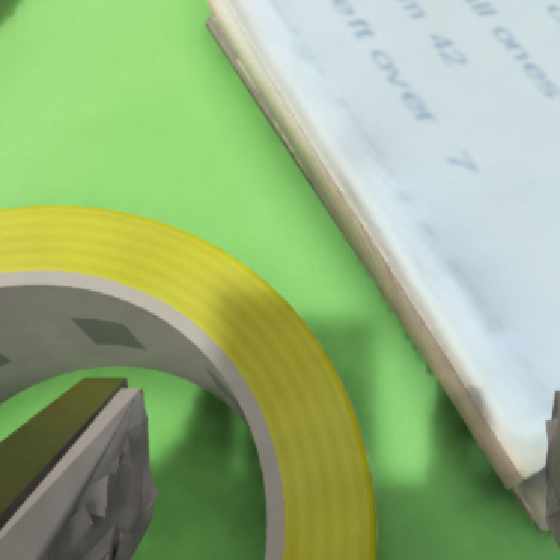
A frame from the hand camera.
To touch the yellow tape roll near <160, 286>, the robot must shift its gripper 3.1 cm to the left, 0.8 cm up and 4.3 cm forward.
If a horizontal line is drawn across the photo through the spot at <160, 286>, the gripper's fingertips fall below it.
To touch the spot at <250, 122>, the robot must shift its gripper 2.6 cm to the left, 3.5 cm up and 11.7 cm forward.
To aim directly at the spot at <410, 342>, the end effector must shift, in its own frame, down.
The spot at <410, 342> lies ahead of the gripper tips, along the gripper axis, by 8.1 cm.
